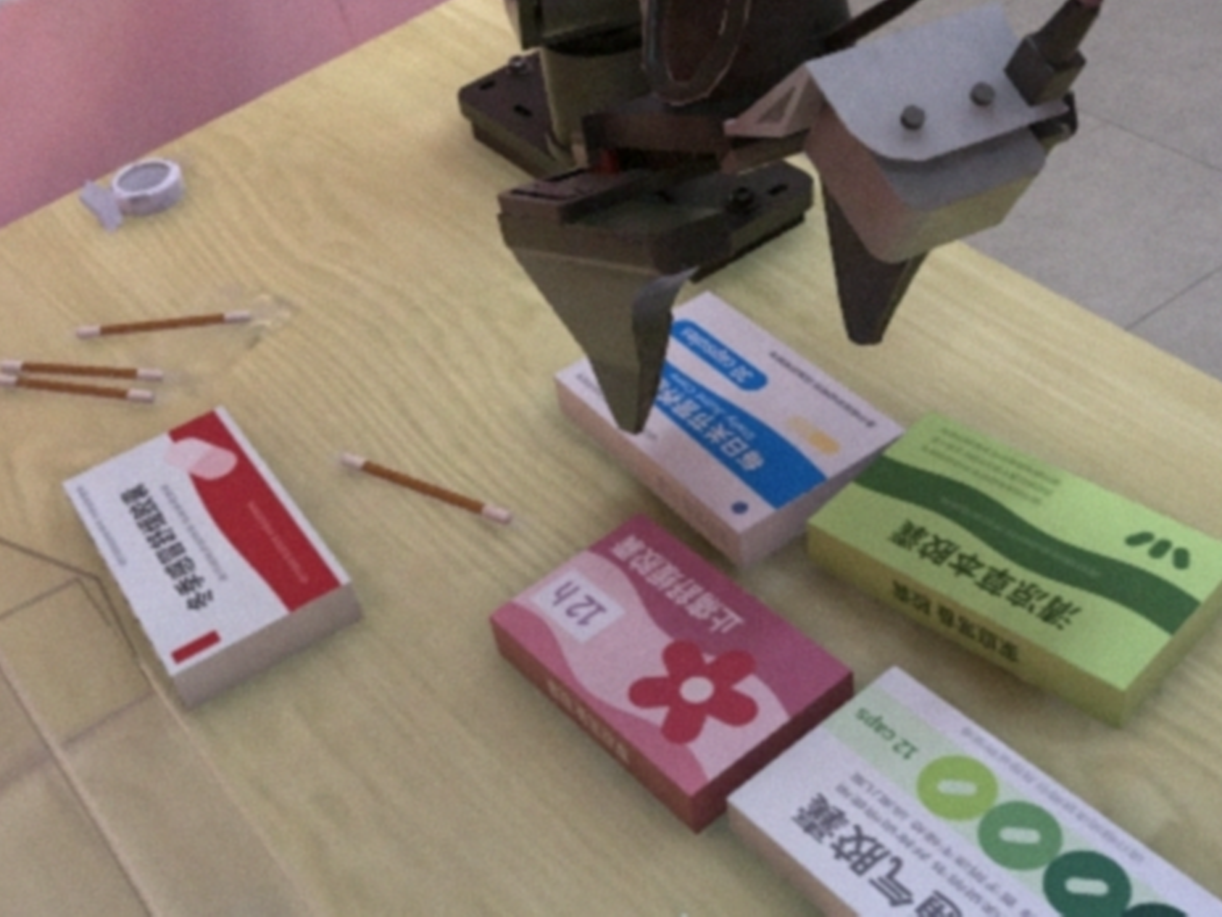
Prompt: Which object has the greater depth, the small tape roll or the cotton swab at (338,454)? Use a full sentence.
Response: Of the two, the small tape roll and the cotton swab at (338,454), the farther is the small tape roll.

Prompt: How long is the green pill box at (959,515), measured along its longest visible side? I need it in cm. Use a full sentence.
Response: The longest measurement of the green pill box at (959,515) is around 12.3 centimeters.

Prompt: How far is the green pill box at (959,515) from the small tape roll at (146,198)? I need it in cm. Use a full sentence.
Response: A straight line from the green pill box at (959,515) to the small tape roll at (146,198) would be 45.6 centimeters long.

